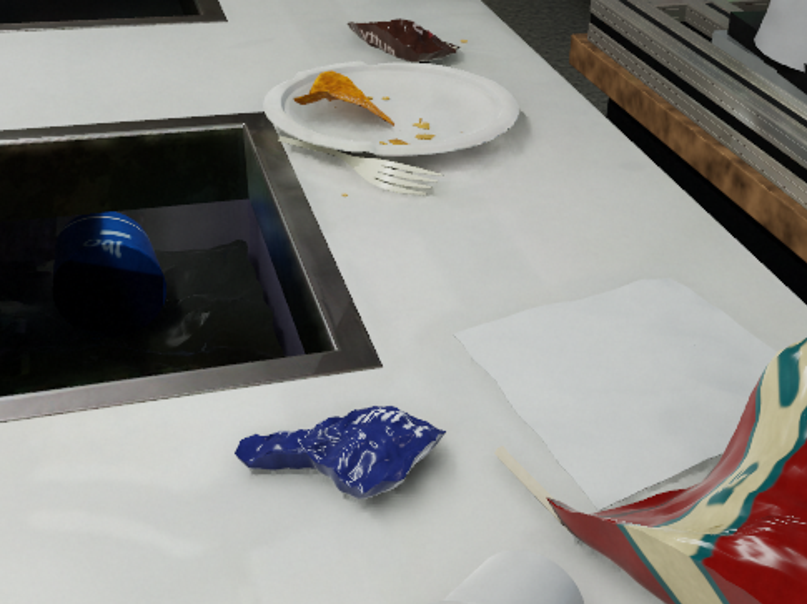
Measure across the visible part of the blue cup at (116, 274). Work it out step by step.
Actual size ≈ 9.8 cm
Endpoints: (53, 274), (162, 274)
Size in the image = 162 − 53 = 109 px
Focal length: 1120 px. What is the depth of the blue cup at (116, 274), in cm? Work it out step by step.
Distance from the camera = focal length × actual size / size in the image = 1120 × 9.8 / 109 = 100.7 cm
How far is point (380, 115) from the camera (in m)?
0.669
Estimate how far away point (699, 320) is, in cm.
50.6
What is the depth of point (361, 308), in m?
0.503
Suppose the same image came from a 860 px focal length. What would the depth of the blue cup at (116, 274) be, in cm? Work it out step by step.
Distance from the camera = focal length × actual size / size in the image = 860 × 9.8 / 109 = 77.3 cm
